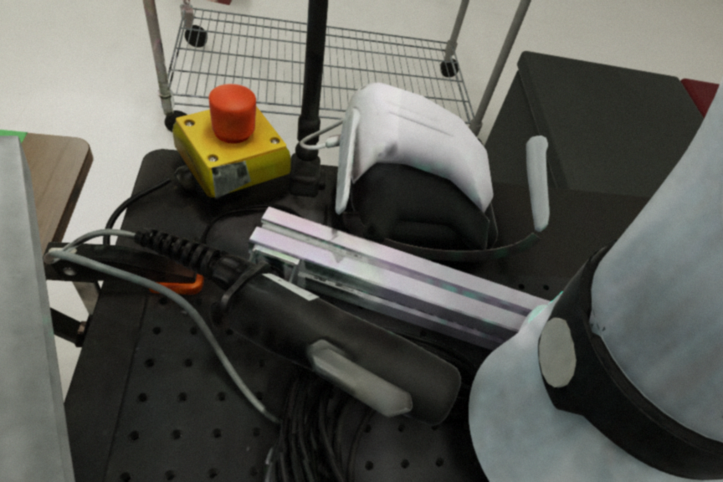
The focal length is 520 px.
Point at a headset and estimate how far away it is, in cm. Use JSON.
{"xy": [384, 140], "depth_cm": 43.3}
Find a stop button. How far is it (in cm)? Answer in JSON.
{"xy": [249, 159], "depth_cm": 44.8}
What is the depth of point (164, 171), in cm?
49.1
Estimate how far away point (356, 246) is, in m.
0.421
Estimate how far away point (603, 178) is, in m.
1.090
